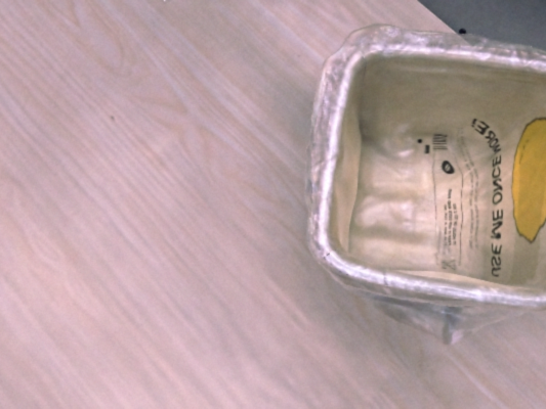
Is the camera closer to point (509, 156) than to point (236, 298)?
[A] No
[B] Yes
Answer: B
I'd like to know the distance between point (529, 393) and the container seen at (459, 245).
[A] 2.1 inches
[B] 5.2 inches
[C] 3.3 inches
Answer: B
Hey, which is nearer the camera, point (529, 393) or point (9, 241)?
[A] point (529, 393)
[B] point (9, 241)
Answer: A
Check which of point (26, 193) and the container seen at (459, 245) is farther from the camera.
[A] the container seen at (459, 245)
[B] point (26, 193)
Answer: B
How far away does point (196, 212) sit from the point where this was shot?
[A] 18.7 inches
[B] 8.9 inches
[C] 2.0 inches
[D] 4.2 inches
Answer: A
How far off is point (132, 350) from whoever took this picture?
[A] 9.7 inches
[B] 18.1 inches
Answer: B
